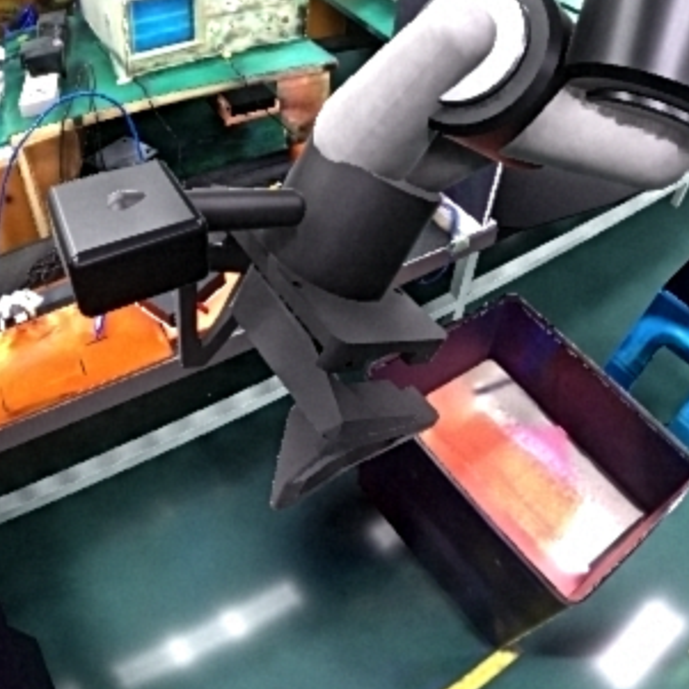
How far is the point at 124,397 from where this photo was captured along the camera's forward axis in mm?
664

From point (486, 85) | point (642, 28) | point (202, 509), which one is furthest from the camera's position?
point (202, 509)

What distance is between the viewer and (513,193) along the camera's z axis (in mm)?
910

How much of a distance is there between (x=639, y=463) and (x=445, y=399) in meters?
0.469

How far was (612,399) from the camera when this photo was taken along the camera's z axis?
1060 millimetres

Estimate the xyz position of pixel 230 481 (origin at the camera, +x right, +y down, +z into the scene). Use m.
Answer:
(-0.298, 0.359, 1.408)

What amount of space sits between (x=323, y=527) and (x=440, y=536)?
13.79 inches

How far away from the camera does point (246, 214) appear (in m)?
0.174

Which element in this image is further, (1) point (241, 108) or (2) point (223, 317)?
(1) point (241, 108)

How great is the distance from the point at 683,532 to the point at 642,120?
1.558m

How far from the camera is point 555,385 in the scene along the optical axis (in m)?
1.204

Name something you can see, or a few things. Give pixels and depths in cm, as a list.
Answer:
- orange board (28,335): 66.6 cm
- blue plastic stool (683,314): 118.3 cm
- black bin (445,536): 107.4 cm
- bench oscilloscope (159,17): 70.6 cm

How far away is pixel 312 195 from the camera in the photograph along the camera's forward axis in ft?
0.614

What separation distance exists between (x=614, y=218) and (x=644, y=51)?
2045 millimetres

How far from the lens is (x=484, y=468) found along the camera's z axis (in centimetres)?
117.8

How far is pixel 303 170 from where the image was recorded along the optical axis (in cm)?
19.0

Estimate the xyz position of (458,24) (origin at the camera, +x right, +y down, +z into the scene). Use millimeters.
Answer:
(29, -85, 129)

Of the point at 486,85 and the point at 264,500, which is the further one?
the point at 264,500
